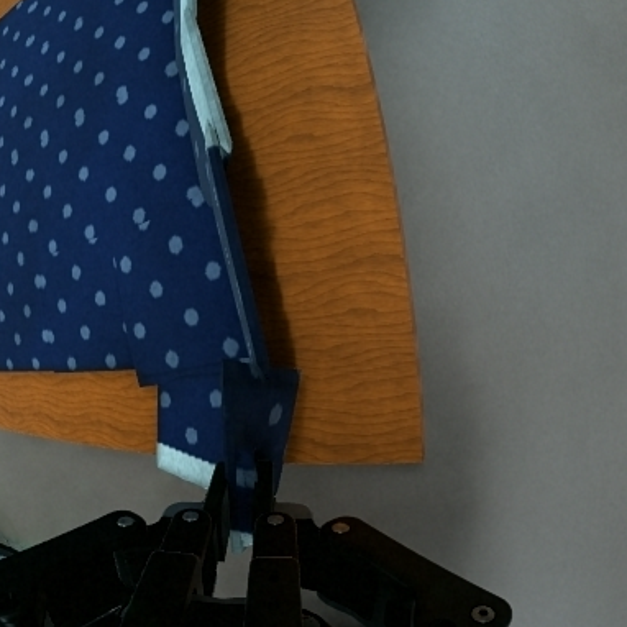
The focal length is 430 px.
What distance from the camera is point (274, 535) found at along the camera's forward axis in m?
0.107

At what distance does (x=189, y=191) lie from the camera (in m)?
0.196

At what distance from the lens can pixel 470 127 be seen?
0.728 ft

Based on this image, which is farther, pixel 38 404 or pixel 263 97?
pixel 38 404

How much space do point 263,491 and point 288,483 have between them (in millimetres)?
162

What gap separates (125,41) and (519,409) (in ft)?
1.041

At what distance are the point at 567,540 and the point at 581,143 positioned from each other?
250 millimetres

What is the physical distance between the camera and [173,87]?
0.192 m

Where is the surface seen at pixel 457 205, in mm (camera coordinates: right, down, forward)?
(82, -60, 231)

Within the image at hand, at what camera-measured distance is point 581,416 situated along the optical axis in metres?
0.221

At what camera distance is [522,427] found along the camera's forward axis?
0.765 ft

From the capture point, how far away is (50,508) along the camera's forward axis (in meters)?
0.382

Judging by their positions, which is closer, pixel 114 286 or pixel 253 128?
pixel 253 128

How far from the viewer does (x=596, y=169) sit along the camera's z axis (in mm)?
202

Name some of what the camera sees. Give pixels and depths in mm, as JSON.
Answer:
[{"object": "polka dot cloth", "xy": [123, 100], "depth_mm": 203}]

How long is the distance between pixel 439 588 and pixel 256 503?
63mm

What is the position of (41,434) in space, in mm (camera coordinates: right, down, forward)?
(-195, 91, 262)

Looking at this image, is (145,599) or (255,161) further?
(255,161)
